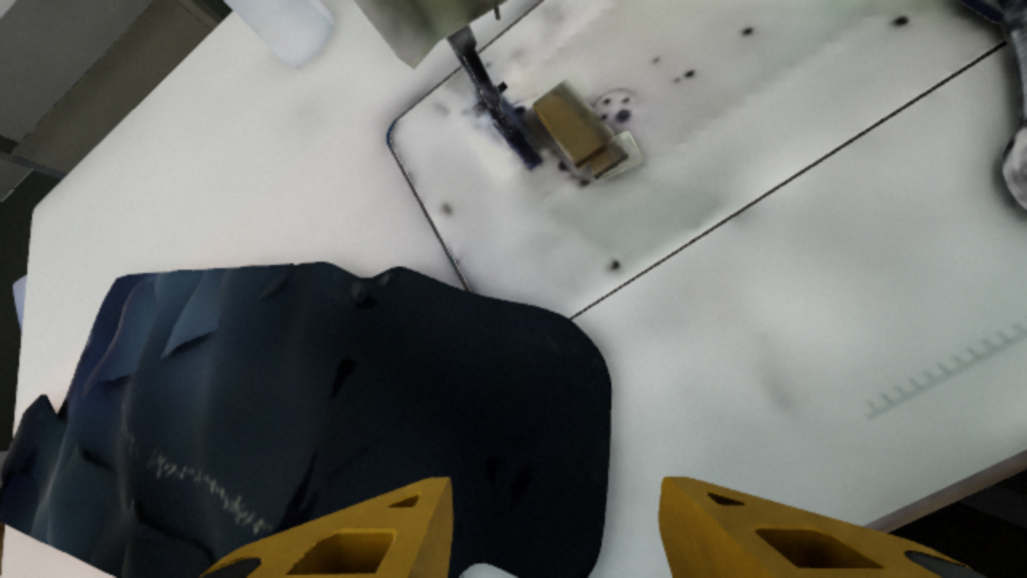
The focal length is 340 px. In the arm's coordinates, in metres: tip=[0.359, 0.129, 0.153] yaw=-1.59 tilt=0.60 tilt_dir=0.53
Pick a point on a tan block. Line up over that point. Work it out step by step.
Tan block: pixel (554, 113)
Going straight down, the gripper lands at: (596, 438)
Error right in the picture ≈ -0.013 m
Error up in the picture ≈ 0.163 m
Picture right, in the arm's axes = (cos(yaw), sin(yaw)) = (cos(-1.59), sin(-1.59)) = (-0.019, -1.000)
Picture up, in the arm's axes = (-sin(yaw), cos(yaw)) = (1.000, -0.019)
Move = error right × picture right + error up × picture up = -0.013 × (-0.019, -1.000) + 0.163 × (1.000, -0.019) = (0.163, 0.010) m
Goal = tip + move = (0.359, 0.129) + (0.163, 0.010) = (0.522, 0.139) m
Distance to move = √(0.163² + 0.010²) = 0.163 m
Lined up before the move (within 0.02 m)? 0.163 ≥ 0.02, so no
